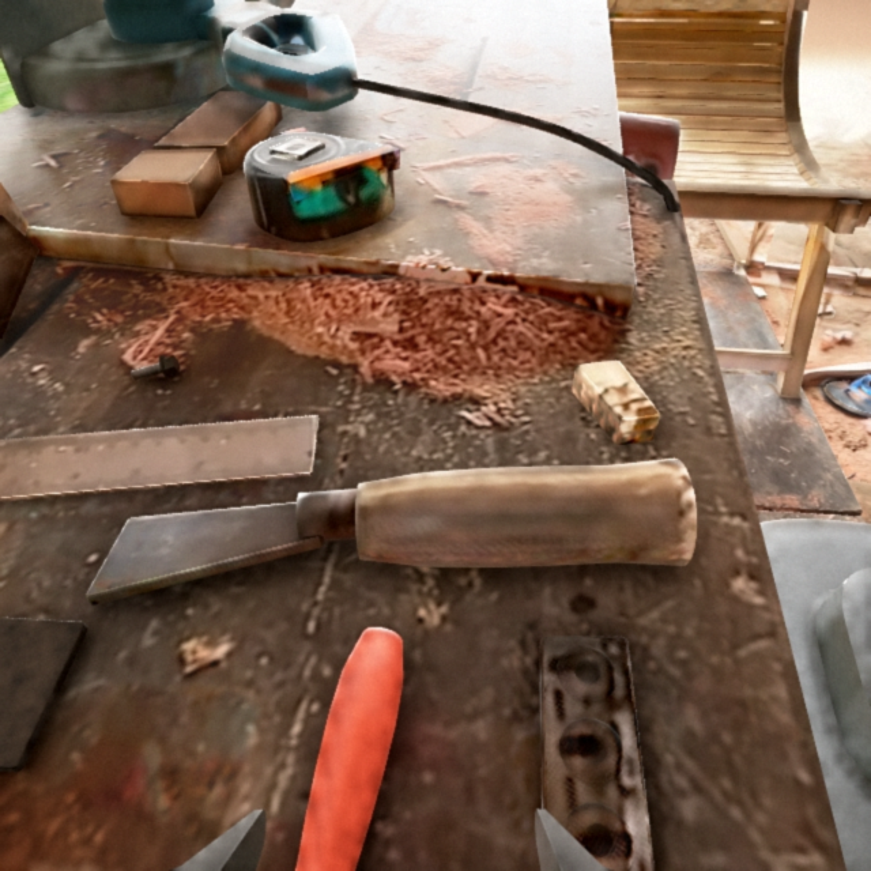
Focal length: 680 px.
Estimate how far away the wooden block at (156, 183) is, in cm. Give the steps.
Physical span ≈ 7.2 cm
Endpoints: (110, 183), (222, 183)
Apparent span = 222 - 110 = 112 px
Distance = focal length · physical span / apparent span = 680 · 7.2 / 112 = 43.7 cm
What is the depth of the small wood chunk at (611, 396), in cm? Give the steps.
Physical span ≈ 4.8 cm
Endpoints: (585, 363), (647, 440)
Apparent span = √((647 - 585)² + (440 - 363)²) = 99 px
Distance = focal length · physical span / apparent span = 680 · 4.8 / 99 = 33.0 cm
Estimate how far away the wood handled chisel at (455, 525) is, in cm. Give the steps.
Physical span ≈ 22.3 cm
Endpoints: (111, 548), (696, 509)
Apparent span = √((696 - 111)² + (548 - 509)²) = 586 px
Distance = focal length · physical span / apparent span = 680 · 22.3 / 586 = 25.9 cm
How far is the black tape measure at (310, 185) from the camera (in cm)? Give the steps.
Physical span ≈ 8.9 cm
Endpoints: (247, 185), (394, 185)
Apparent span = 394 - 247 = 147 px
Distance = focal length · physical span / apparent span = 680 · 8.9 / 147 = 41.2 cm
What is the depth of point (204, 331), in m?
0.388
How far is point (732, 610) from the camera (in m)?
0.260
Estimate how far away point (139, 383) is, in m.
0.357
